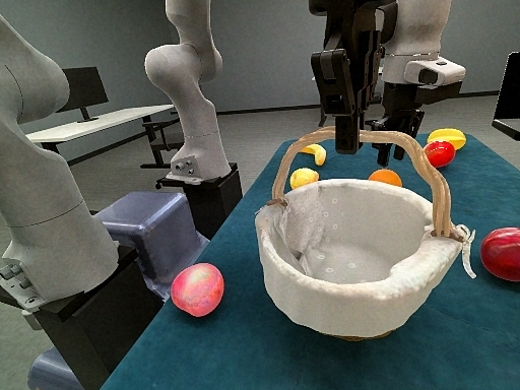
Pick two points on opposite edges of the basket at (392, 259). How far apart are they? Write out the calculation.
Physical span ≈ 20.5 cm
Opposite edges: (294, 142), (409, 316)
Span in pixels = √((409 - 294)² + (316 - 142)²) = 209 px
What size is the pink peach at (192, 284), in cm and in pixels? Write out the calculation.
Physical span ≈ 7.2 cm
Opposite edges: (176, 276), (220, 299)
Span in pixels = √((220 - 176)² + (299 - 276)²) = 50 px
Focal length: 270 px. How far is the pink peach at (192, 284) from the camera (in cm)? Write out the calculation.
Distance = focal length × physical span / span in pixels = 270 × 7.2 / 50 = 38.9 cm
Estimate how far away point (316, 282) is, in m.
0.241
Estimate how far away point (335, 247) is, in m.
0.440
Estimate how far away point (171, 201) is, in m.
0.741
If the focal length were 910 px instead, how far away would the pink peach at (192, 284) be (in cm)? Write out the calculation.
Distance = focal length × physical span / span in pixels = 910 × 7.2 / 50 = 131.0 cm
